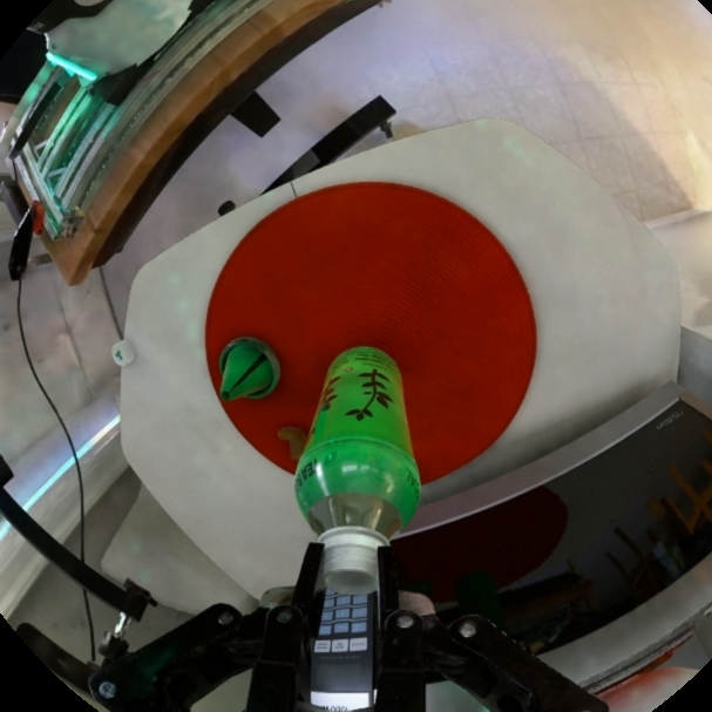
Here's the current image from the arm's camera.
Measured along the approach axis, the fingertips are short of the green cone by 18.9 centimeters.
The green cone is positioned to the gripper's left.
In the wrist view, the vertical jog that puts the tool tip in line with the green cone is 5.3 centimeters up.
